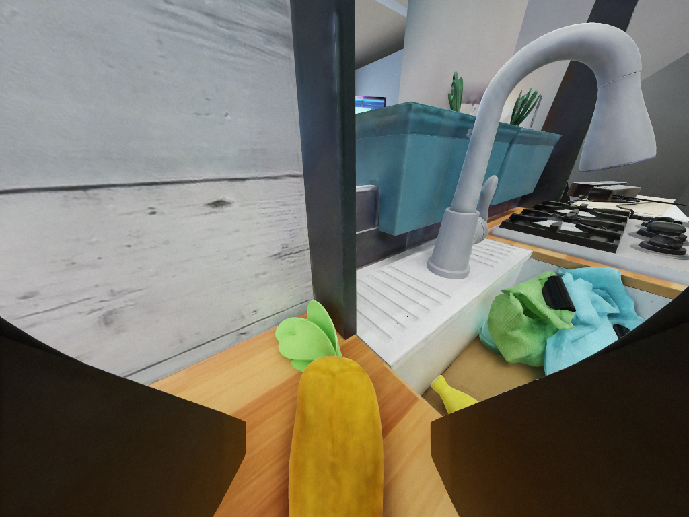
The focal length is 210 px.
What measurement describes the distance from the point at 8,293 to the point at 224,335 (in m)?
0.094

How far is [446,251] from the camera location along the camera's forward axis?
9.62 inches

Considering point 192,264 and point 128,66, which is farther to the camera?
point 192,264

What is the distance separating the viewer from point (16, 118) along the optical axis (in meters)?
0.078

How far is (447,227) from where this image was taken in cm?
23.8

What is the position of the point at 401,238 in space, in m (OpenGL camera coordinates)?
(0.081, 0.028, -0.301)

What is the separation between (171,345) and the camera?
0.442ft

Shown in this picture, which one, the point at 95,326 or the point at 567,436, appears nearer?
the point at 567,436

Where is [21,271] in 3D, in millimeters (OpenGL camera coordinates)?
(-137, -6, -90)

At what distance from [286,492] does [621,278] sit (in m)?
0.414

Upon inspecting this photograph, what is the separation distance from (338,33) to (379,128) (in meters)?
0.119

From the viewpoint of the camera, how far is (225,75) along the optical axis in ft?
0.352

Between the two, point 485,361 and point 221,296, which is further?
point 485,361

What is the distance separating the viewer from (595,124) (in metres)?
0.165

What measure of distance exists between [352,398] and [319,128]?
0.456ft

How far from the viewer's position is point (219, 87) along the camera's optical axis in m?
0.107

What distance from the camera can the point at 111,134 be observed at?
0.092 metres
